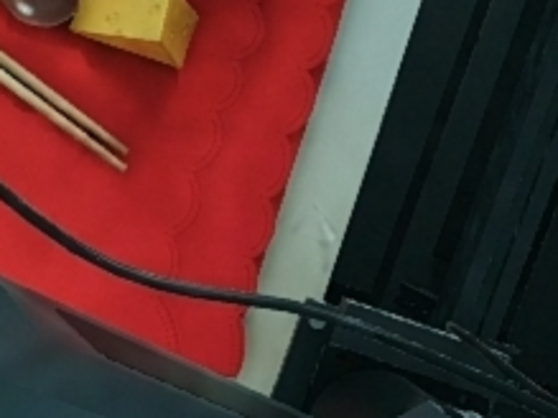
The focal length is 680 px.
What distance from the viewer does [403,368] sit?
1.291 ft

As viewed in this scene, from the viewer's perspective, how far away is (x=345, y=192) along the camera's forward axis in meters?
0.42

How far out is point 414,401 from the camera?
34.3 centimetres

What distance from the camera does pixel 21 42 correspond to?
14.87 inches

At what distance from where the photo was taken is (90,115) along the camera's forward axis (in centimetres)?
38.9

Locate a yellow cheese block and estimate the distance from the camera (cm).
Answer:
[166, 26], 35.3 cm

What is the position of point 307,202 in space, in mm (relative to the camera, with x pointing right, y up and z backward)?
(13, 4, -417)

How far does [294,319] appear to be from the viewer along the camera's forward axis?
420mm

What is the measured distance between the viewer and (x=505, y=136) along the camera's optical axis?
466 millimetres

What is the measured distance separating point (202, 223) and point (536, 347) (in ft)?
0.71

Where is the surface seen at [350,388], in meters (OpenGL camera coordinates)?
(0.033, -0.093, -0.368)

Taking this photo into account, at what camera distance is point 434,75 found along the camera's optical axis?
39.13 inches
